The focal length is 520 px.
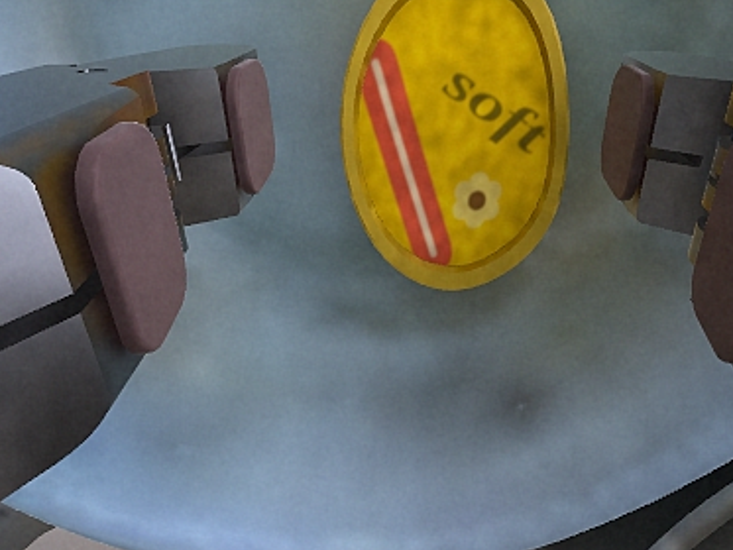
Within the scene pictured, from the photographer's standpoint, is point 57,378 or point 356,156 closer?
point 57,378

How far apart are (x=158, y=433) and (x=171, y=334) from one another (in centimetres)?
3.6

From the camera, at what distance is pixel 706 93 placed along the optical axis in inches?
3.64

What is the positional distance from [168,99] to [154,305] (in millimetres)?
51

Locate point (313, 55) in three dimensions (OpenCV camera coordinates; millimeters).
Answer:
(-19, -83, 193)

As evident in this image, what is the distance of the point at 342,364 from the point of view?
6.95 inches

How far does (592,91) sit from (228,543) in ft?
0.600

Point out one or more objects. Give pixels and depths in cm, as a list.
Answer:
- yellow oval tub [435,189]: 15.7 cm

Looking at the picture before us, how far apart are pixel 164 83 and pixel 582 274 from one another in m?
0.129

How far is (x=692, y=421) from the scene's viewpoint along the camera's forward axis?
105 millimetres

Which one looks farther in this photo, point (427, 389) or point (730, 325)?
point (427, 389)

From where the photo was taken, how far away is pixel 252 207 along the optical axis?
8.36 inches

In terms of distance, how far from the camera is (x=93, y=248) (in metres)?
0.065

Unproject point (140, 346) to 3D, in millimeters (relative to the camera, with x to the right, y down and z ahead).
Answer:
(-29, 9, 73)

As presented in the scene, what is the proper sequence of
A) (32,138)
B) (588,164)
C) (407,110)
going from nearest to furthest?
(32,138) < (407,110) < (588,164)

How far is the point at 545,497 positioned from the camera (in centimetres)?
11.5

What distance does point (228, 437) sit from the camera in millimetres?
151

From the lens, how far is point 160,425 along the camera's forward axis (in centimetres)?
15.0
